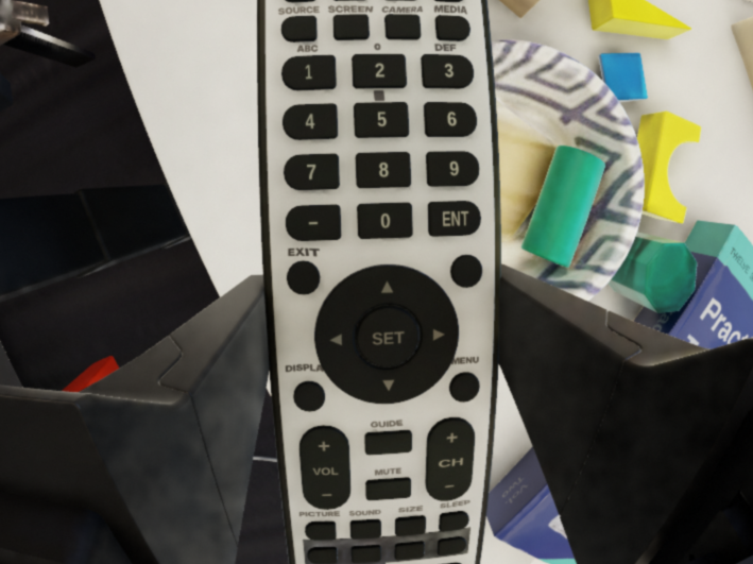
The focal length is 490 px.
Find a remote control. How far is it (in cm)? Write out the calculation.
Position in the image: (423, 400)
Opposite edges: (262, 254), (501, 246)
Size in the image = sqrt((501 - 262)**2 + (254 - 246)**2) = 239 px
Real size ~ 4.8 cm
Distance from the camera = focal length * real size / size in the image = 490 * 4.8 / 239 = 9.8 cm
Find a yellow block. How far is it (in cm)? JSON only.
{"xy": [665, 125], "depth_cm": 23.5}
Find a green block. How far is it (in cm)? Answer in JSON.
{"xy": [568, 203], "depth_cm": 23.6}
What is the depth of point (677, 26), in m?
0.230
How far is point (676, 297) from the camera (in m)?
0.222
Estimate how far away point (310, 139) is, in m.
0.095
